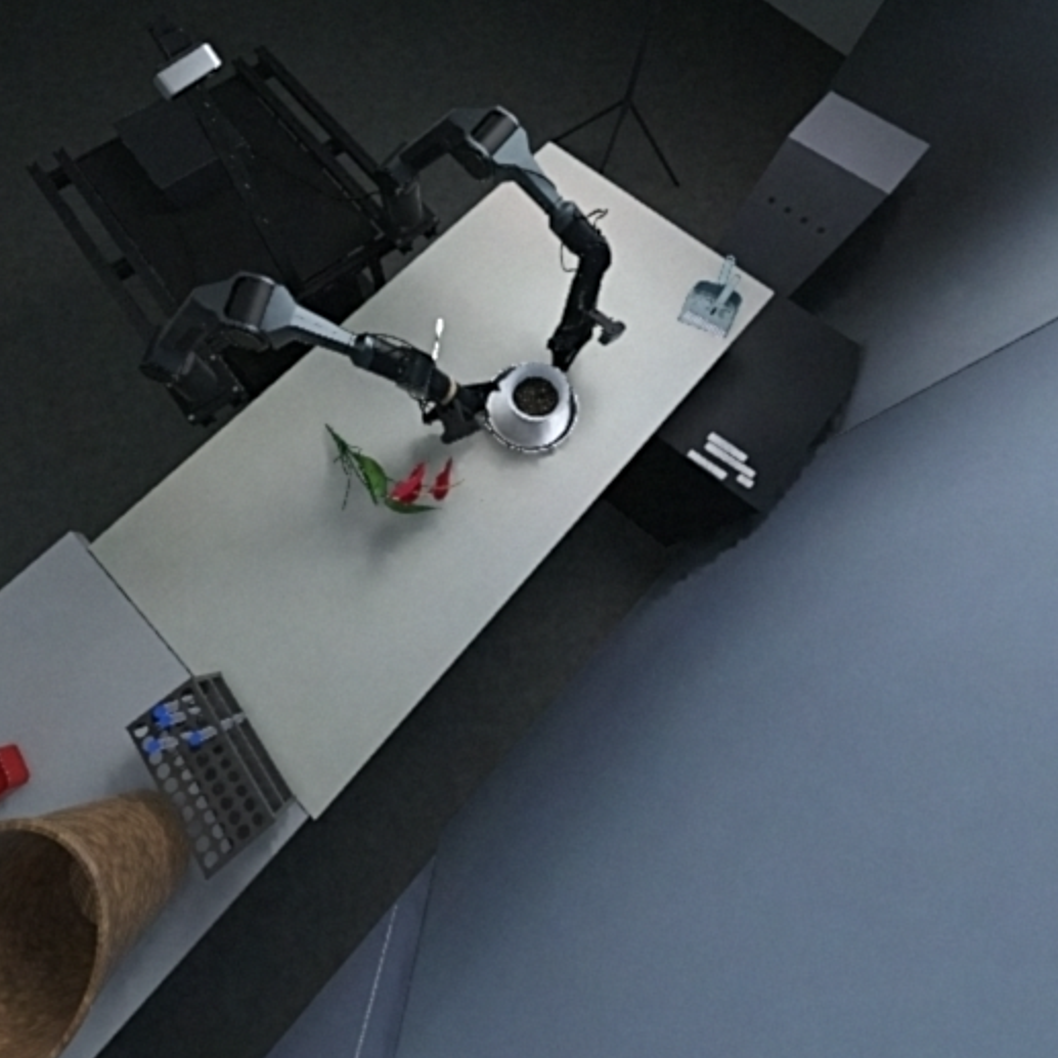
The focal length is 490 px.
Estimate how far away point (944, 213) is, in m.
1.10
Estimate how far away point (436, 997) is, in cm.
69.8
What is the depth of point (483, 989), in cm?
61.7
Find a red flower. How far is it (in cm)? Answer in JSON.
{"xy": [406, 492], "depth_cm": 82.1}
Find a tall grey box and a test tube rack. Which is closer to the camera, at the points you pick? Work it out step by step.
Tall grey box: at (821, 181), depth ≈ 120.8 cm
Test tube rack: at (250, 805), depth ≈ 80.1 cm
Comparison: 80.1 < 120.8
Closer to the camera: test tube rack
